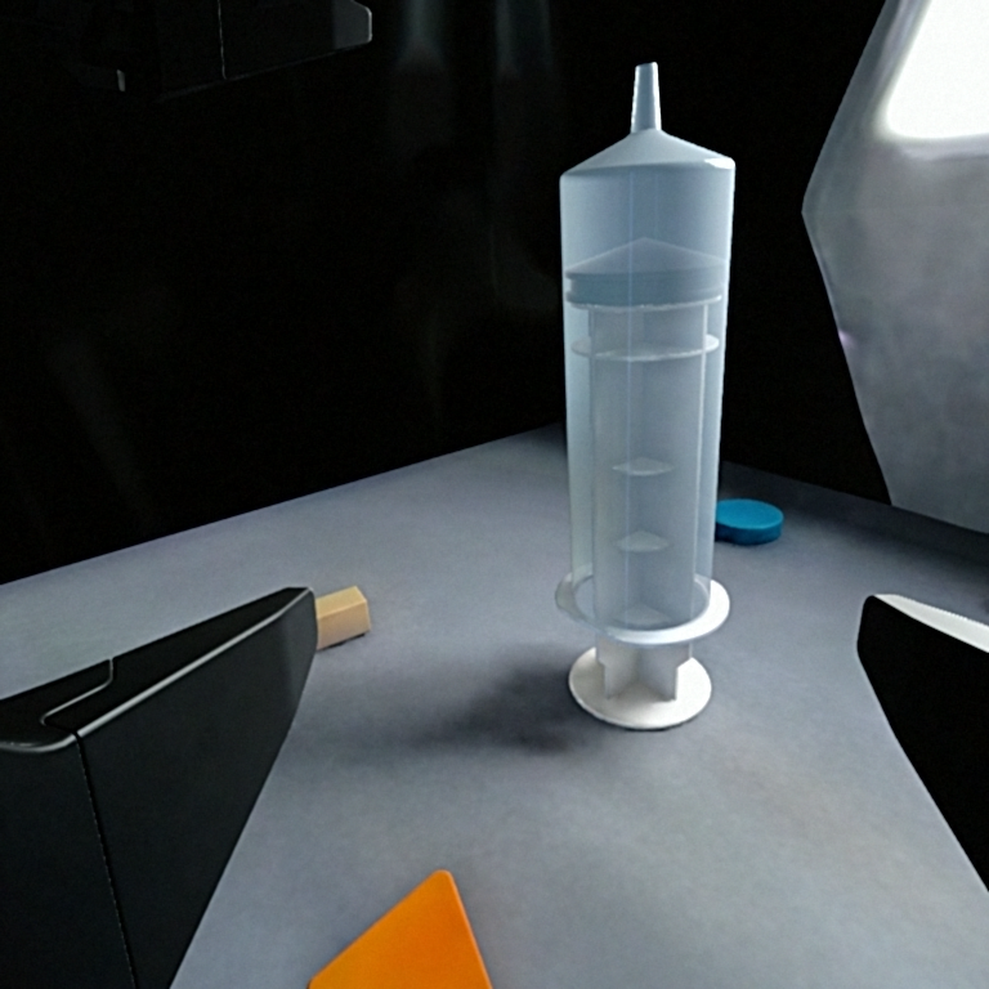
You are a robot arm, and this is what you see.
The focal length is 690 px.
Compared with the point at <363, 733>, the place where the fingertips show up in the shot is higher.
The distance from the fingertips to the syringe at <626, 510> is 188 mm.
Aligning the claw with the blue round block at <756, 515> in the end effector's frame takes 159 mm to the right and 120 mm down.
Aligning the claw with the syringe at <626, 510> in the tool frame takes 32 mm to the right and 43 mm down.
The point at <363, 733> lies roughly 265 mm from the fingertips.
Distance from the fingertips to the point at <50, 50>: 232 mm.
